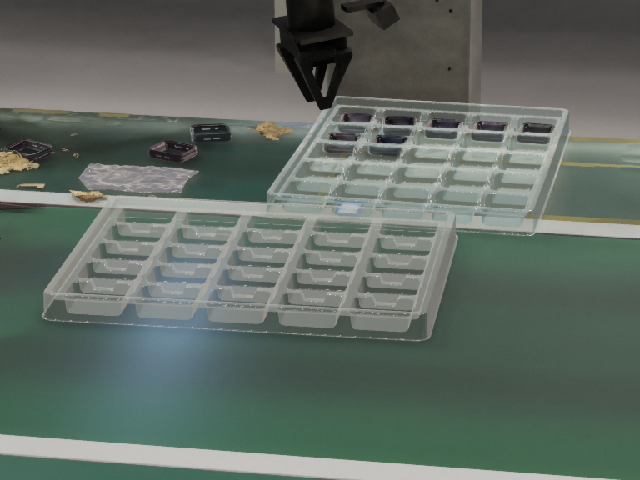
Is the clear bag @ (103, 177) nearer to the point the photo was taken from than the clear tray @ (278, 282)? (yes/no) No
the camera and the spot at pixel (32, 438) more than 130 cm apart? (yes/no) Yes
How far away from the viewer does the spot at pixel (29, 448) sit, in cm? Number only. 207
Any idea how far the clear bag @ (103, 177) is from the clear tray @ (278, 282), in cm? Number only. 43
